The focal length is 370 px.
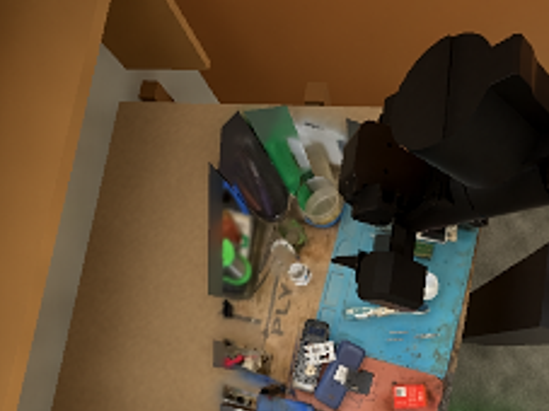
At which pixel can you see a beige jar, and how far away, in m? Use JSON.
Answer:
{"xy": [313, 206], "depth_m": 0.660}

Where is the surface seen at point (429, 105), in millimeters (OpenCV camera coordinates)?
(81, -43, 203)

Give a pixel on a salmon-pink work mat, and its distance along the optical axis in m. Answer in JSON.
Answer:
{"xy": [383, 397], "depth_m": 0.537}

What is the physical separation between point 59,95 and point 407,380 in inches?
25.54

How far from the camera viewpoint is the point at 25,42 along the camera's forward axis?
0.624m

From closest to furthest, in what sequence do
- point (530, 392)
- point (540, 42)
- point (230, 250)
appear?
point (230, 250) → point (540, 42) → point (530, 392)

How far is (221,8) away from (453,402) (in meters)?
1.355

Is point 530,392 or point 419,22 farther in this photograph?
point 530,392

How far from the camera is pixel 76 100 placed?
22.16 inches

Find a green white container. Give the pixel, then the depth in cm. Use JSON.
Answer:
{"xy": [269, 119], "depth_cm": 76.3}

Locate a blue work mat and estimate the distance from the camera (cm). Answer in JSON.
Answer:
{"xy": [443, 308], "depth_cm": 56.9}

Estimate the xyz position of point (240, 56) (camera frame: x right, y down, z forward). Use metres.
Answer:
(-0.075, -0.348, 1.159)

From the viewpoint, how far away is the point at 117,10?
807 millimetres

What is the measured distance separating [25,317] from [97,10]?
16.39 inches

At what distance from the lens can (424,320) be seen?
0.570 m

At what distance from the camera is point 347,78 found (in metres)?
1.136

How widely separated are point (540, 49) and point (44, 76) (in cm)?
96.7

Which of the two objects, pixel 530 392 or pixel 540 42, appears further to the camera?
pixel 530 392

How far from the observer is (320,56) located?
3.569ft

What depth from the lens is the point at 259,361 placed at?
61.8 centimetres

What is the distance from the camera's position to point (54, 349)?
72.3 centimetres
